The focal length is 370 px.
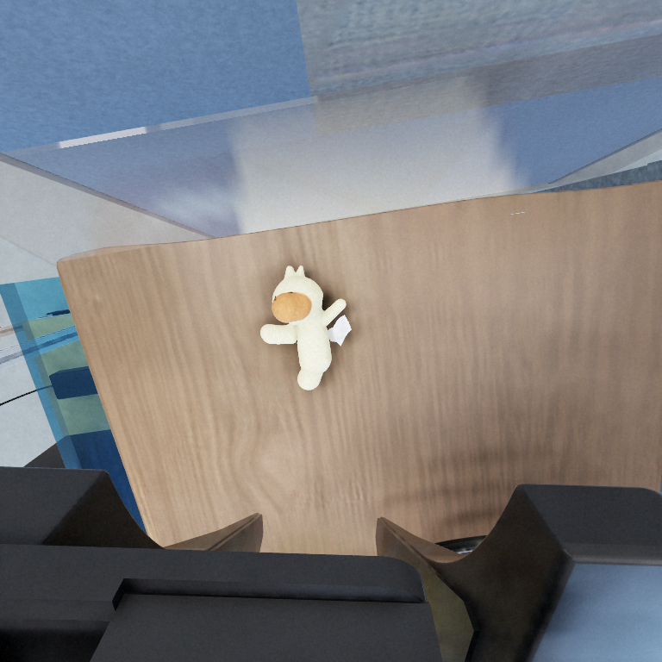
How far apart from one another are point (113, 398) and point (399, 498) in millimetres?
221

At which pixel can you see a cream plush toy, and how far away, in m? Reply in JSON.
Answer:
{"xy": [302, 295], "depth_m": 0.210}

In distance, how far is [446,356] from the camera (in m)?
0.249

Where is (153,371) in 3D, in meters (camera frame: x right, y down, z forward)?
(-0.123, 0.028, 0.253)

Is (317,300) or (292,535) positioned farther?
(292,535)

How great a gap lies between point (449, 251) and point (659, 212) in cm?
13.1

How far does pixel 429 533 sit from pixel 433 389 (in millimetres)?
121

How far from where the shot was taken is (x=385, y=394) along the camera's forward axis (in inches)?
10.09

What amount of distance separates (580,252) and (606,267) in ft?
0.068

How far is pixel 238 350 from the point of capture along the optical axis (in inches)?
9.80

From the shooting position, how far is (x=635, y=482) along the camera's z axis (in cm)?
27.2

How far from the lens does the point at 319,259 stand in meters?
0.234

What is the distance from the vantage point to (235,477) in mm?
273

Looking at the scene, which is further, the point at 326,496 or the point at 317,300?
the point at 326,496

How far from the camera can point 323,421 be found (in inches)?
10.29

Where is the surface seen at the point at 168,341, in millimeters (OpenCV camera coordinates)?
(-110, 7, 248)

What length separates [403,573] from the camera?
0.118 ft
